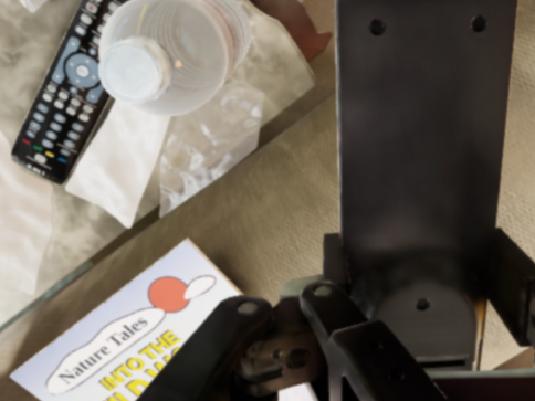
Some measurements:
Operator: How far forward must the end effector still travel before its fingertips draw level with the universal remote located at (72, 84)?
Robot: 0.222 m
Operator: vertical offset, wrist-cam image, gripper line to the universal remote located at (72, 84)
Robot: up: 0.036 m
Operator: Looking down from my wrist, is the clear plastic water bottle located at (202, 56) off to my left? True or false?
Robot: true
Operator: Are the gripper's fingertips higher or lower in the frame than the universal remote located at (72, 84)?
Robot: lower
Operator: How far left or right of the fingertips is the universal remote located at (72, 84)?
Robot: left: 0.220 m
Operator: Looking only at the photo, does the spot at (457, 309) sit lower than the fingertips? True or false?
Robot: true
